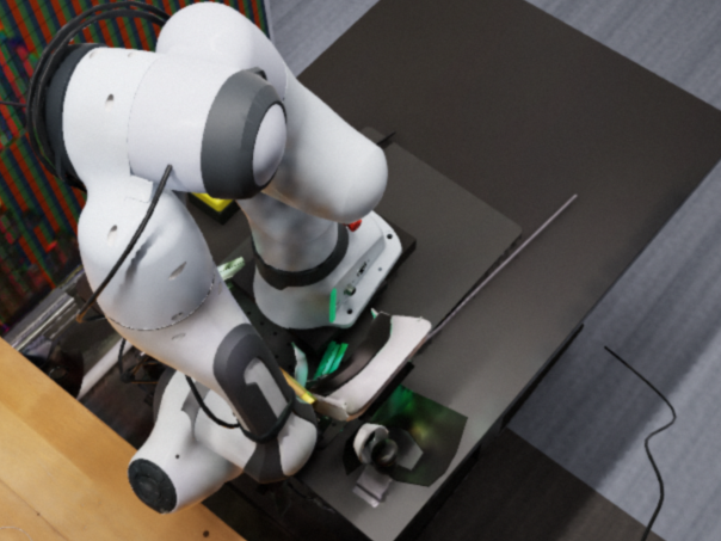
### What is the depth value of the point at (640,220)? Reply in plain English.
Its depth is about 1.62 m.

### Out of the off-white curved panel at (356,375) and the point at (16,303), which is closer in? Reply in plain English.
The off-white curved panel at (356,375), by the look of it.

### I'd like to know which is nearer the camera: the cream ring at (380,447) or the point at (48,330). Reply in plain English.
The nearer one is the cream ring at (380,447).

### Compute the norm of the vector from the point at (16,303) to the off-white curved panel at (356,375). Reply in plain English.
Best guess: 1.25 m.

